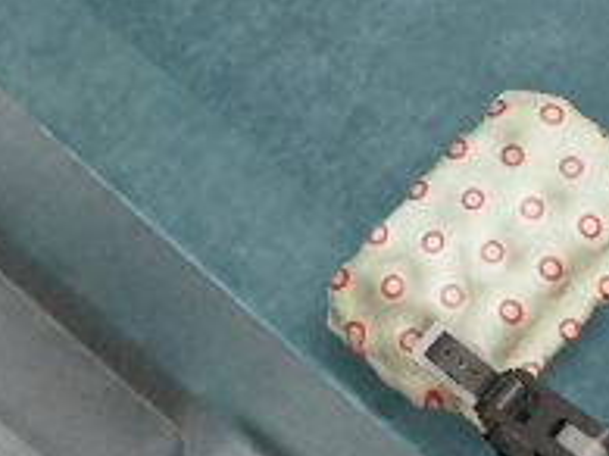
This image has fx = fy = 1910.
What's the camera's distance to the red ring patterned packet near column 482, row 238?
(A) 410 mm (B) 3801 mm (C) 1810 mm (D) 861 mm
D
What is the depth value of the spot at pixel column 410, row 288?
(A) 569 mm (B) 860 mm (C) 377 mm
B
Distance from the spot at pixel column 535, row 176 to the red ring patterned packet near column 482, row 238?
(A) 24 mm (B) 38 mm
B
